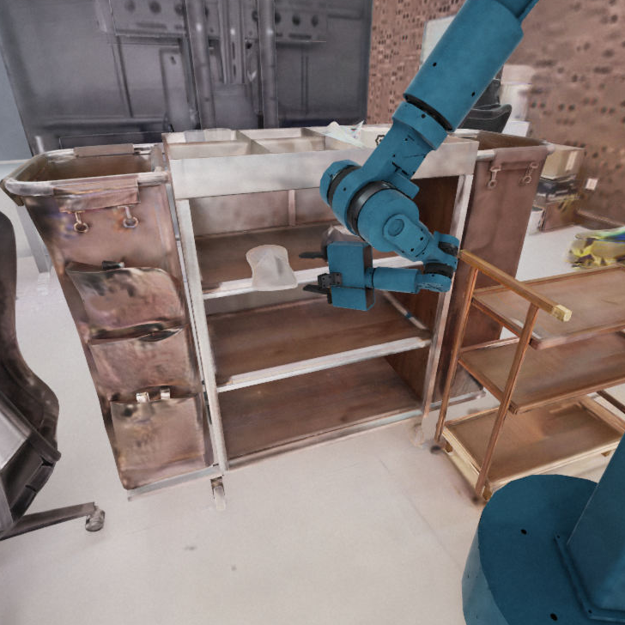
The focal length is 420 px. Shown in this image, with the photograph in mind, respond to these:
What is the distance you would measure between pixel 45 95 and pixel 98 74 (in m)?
0.162

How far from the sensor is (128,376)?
1.072 metres

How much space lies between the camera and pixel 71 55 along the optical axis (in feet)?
3.881

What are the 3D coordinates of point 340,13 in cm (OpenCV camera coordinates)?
(10.0, -107.4, 148.7)

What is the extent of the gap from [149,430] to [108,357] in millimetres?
252

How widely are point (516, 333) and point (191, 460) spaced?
1021 millimetres

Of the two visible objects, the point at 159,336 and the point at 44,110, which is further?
the point at 44,110

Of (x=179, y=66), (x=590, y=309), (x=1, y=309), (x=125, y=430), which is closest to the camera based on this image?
(x=1, y=309)

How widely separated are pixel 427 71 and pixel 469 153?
653 mm

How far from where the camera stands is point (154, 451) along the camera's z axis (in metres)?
1.197

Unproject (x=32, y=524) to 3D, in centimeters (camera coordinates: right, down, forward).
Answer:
(-82.1, 62.3, 122.3)

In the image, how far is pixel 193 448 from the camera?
49.79 inches

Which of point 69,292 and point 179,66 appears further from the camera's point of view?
point 179,66

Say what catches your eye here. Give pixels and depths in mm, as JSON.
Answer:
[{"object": "brown three-tier rack", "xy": [584, 324], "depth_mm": 1142}, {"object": "light grey slipper", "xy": [276, 263], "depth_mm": 1068}]

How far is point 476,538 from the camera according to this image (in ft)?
3.408

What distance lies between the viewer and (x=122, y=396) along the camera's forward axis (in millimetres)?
1117

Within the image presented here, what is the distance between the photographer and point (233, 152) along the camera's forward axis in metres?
1.098

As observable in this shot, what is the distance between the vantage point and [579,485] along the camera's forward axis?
1.146 meters
